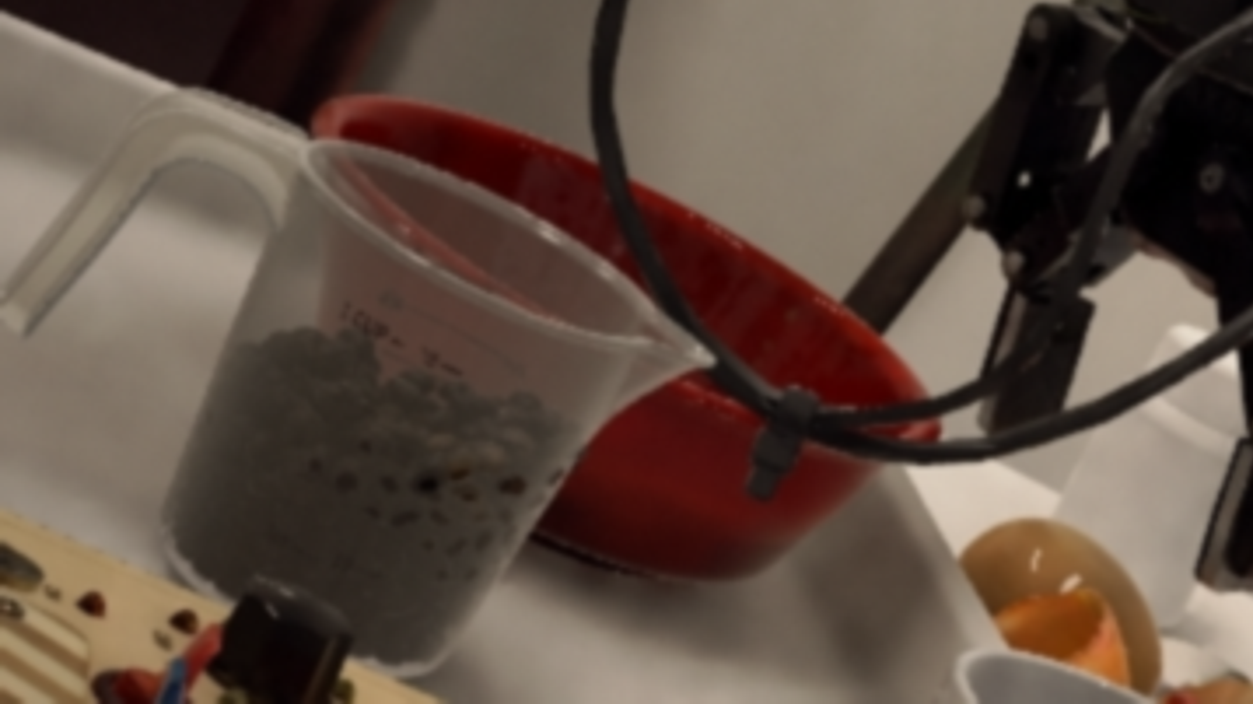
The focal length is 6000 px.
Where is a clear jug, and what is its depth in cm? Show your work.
Location: (439, 376)
Edges: (161, 539), (472, 183)
Size in pixels = sqrt((472 - 161)^2 + (539 - 183)^2) = 473 px
Physical size ≈ 10.2 cm
Distance from the camera = focal length * physical size / size in pixels = 6000 * 10.2 / 473 = 129.4 cm
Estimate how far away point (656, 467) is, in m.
1.336
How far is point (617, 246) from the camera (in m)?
1.468
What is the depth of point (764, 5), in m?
2.484
